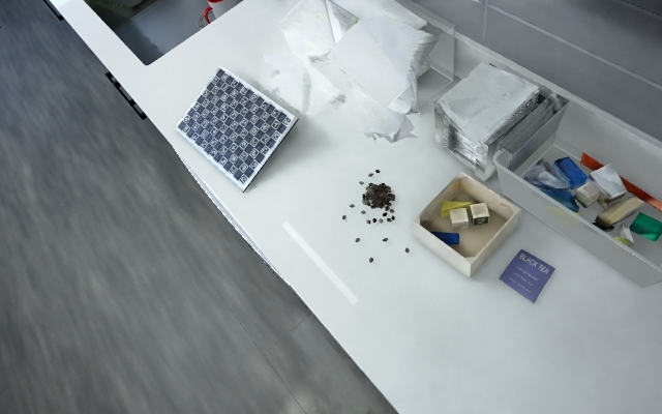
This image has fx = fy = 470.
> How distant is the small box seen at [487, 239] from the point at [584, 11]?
40.0 cm.
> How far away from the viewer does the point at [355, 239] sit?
91.9 cm.
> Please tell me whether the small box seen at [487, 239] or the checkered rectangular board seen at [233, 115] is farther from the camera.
The checkered rectangular board.
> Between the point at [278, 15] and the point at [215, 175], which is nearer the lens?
The point at [215, 175].
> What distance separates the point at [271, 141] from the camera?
103.6 cm.
